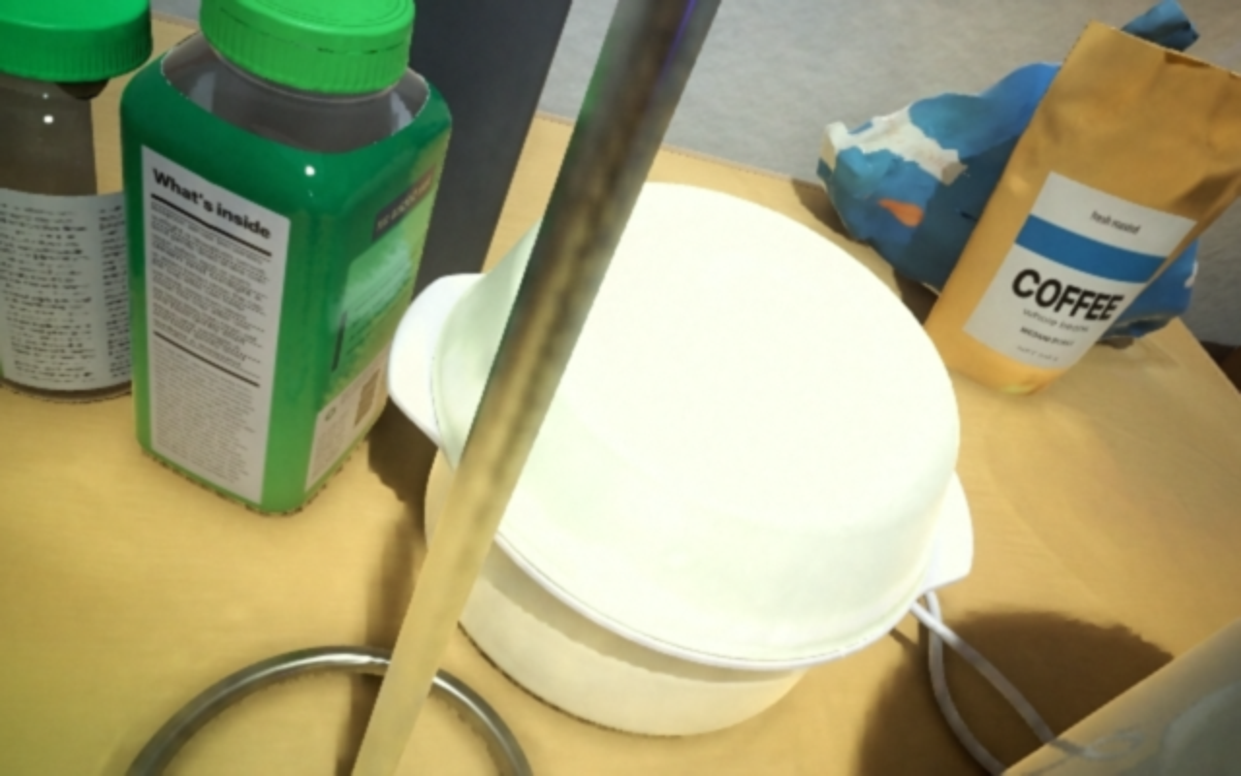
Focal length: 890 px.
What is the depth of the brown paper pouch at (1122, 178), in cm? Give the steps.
Physical size ≈ 22.1 cm
Edge pixels: (1003, 393), (1191, 56)
Size in pixels = √((1191 - 1003)² + (393 - 56)²) = 386 px
Depth = focal length · physical size / size in pixels = 890 · 22.1 / 386 = 51.0 cm
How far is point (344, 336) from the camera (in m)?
0.301
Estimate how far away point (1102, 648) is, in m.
0.462
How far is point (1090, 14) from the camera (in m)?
0.680
